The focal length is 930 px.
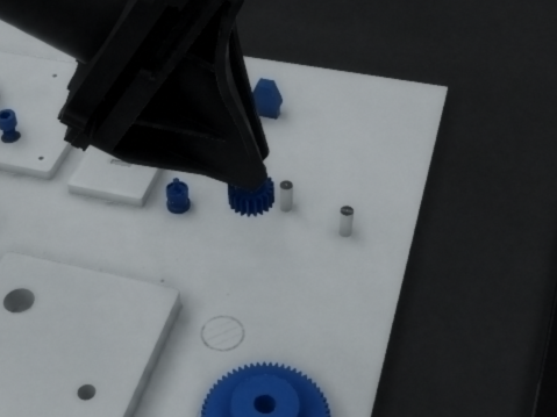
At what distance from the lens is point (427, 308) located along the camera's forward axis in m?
0.522

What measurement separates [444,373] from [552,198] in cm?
15.2

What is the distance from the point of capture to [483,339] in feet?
1.664

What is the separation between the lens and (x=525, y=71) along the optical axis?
2.209 feet

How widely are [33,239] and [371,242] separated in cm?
19.9

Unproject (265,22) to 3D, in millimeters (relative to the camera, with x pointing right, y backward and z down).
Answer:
(-10, -719, -144)

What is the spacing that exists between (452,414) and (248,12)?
377mm

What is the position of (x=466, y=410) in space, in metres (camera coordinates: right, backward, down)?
(0.093, -0.476, 0.100)

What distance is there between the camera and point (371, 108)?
2.082 feet

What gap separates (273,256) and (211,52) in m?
0.191

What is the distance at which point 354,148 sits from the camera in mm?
606

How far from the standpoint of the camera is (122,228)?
55.5cm

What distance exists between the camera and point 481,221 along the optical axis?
1.867 ft

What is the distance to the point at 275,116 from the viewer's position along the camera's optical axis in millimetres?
625

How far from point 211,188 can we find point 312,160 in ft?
0.224

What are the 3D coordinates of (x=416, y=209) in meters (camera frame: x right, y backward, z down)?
(0.082, -0.567, 0.000)

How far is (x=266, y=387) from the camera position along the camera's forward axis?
0.453 m
